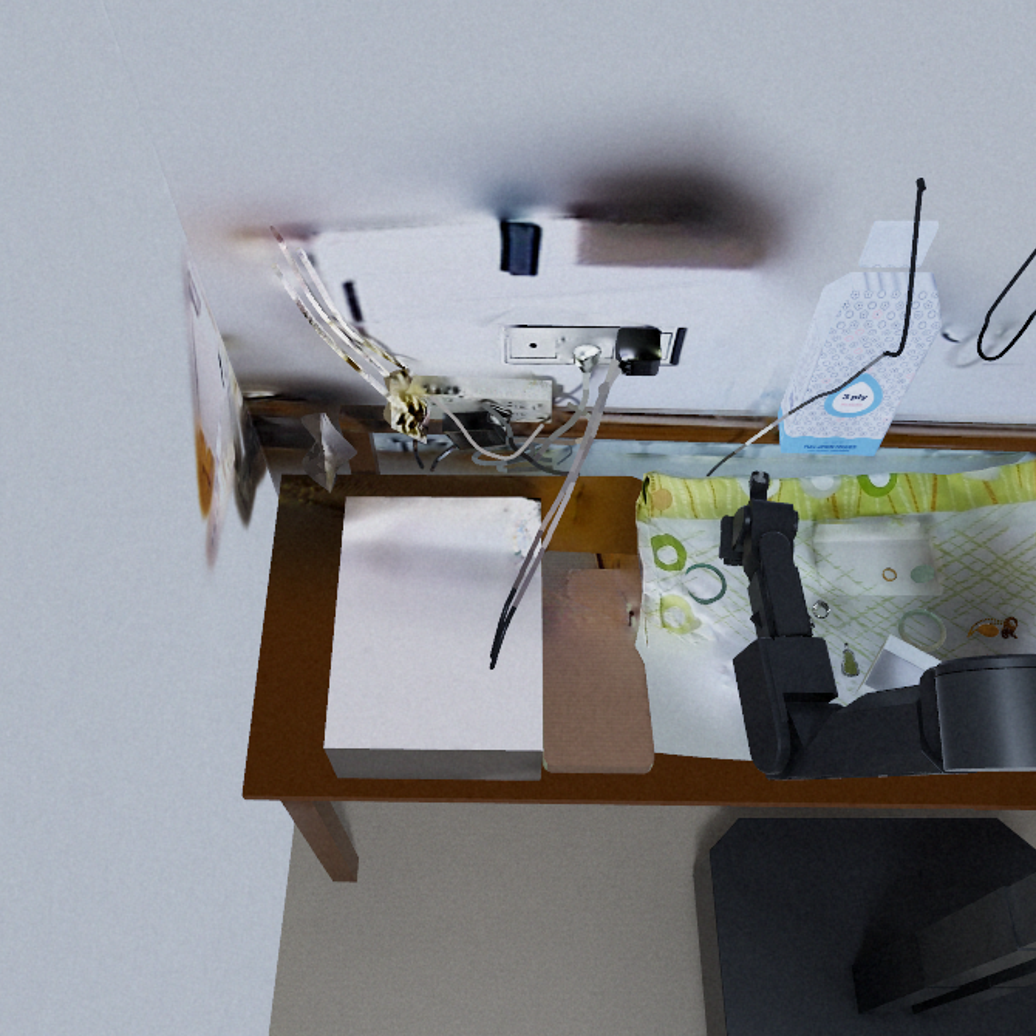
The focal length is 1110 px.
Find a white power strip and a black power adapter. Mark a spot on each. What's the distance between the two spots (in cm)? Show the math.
White power strip: pixel (464, 393), depth ≈ 171.2 cm
Black power adapter: pixel (639, 361), depth ≈ 161.2 cm
Gap across the image ≈ 25.8 cm
Depth gap = 171.2 − 161.2 = 10.0 cm
Distance = √(gap across the image² + depth gap²) = √(25.8² + 10.0²) = 27.7 cm
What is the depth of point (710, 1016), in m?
2.065
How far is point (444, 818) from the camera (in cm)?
234.9
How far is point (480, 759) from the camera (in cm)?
155.0
